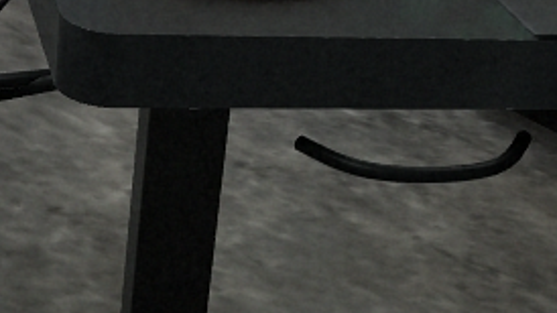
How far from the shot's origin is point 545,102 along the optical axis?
478 mm

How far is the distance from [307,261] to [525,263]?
287mm

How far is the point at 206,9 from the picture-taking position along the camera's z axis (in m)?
0.460

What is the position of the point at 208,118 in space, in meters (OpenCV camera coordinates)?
(-0.067, -0.036, 1.626)

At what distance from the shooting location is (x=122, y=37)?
1.435 ft

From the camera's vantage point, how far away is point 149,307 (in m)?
1.704

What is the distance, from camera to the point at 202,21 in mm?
451

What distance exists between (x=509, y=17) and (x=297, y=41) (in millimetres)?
69

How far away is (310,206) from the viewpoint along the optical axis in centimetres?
230.1

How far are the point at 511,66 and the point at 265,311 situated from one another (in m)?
1.574

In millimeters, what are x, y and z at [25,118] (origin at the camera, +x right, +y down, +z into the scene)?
(-368, -55, 2472)

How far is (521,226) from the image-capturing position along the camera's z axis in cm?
230.8

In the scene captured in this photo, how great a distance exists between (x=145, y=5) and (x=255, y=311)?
1584 millimetres

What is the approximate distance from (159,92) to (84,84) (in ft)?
0.065

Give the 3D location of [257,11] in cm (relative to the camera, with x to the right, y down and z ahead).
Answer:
(-0.6, -4.0, 46.3)

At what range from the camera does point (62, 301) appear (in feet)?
6.566

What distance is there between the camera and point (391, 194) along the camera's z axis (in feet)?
7.747
